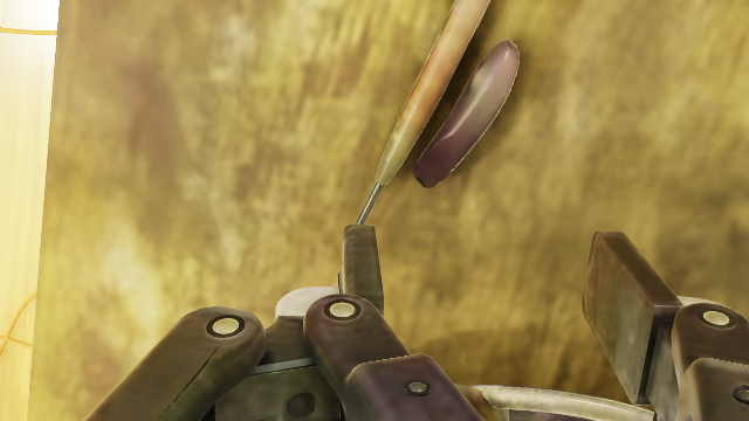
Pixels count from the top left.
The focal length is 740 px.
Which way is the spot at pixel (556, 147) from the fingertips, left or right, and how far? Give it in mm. right: 35
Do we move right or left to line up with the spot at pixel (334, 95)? left
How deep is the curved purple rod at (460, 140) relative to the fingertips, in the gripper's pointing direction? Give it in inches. 2.2
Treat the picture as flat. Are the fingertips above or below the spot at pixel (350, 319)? above
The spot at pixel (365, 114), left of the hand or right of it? left
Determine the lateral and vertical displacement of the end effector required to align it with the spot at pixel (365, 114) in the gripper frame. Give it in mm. left: 25 / up: 17
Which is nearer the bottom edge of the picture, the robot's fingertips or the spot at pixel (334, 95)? the robot's fingertips
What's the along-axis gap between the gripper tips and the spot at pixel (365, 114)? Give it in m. 0.072
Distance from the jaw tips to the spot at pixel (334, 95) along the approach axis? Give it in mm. 73
